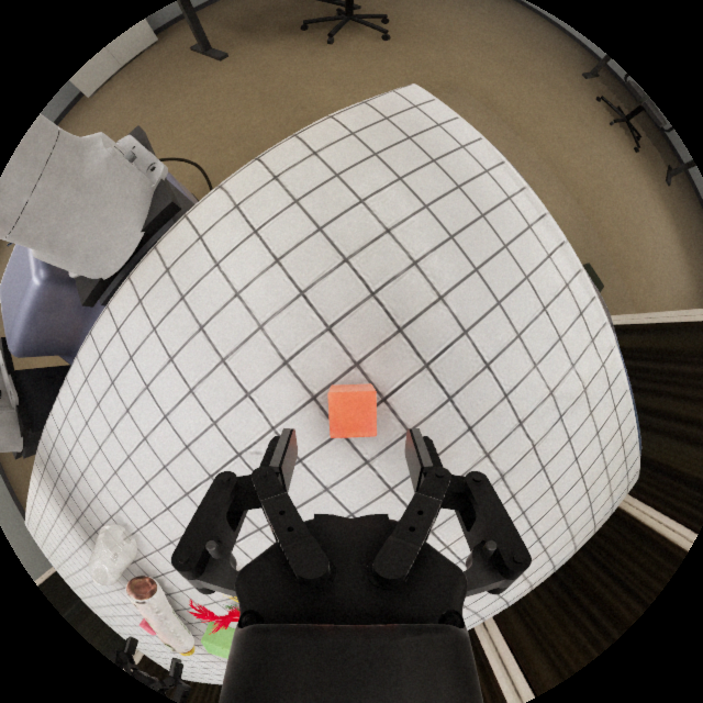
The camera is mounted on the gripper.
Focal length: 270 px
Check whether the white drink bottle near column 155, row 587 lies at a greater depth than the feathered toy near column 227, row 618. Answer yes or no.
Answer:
Yes
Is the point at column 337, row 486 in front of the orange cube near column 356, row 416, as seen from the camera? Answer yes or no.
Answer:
No
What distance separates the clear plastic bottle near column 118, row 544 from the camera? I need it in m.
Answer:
0.197 m
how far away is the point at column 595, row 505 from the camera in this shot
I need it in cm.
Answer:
24.0 cm
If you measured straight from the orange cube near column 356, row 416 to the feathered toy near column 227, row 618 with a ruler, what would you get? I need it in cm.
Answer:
31.8 cm
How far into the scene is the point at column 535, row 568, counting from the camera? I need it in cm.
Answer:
24.2 cm
